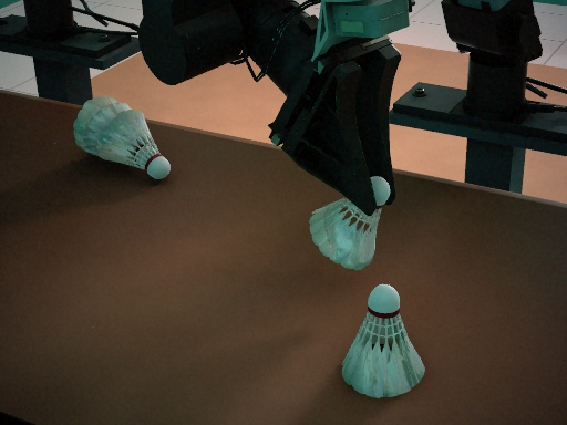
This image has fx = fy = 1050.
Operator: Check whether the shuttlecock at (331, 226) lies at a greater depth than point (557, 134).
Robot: no
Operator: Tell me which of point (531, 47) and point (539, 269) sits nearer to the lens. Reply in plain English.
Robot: Between point (539, 269) and point (531, 47), the nearer to the camera turns out to be point (539, 269).
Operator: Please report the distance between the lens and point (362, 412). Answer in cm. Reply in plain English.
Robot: Looking through the camera, point (362, 412) is about 73.9cm away.
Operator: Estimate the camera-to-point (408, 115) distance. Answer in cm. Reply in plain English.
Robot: Point (408, 115) is at a depth of 116.2cm.
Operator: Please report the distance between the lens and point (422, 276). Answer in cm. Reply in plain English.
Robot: Point (422, 276) sits 89.7cm from the camera.
